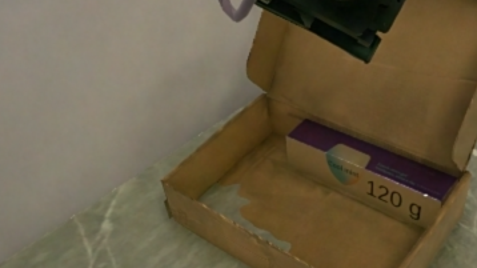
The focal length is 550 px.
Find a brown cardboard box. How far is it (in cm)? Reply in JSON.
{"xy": [340, 236], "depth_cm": 57.6}
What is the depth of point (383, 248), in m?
0.558
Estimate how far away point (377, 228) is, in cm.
57.8
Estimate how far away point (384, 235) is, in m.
0.571
